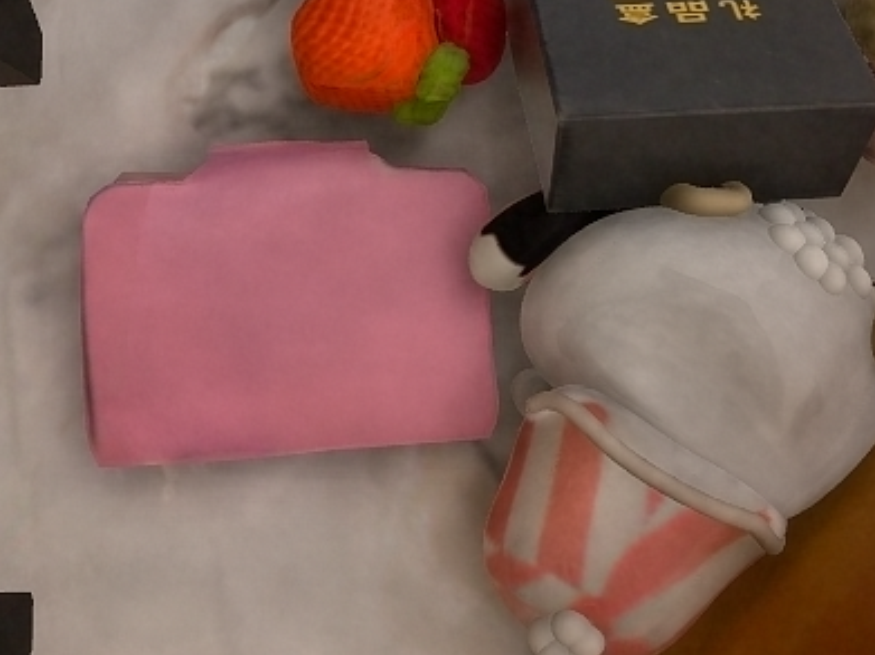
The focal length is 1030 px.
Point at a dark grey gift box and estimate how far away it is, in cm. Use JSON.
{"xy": [744, 14], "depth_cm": 23.9}
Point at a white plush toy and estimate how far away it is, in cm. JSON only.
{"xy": [654, 481], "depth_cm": 21.5}
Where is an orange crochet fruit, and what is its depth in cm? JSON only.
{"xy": [441, 23], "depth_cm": 25.6}
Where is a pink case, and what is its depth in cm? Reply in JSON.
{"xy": [370, 264], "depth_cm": 25.3}
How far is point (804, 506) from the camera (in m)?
0.226
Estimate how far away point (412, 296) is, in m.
0.253
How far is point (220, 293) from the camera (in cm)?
24.8
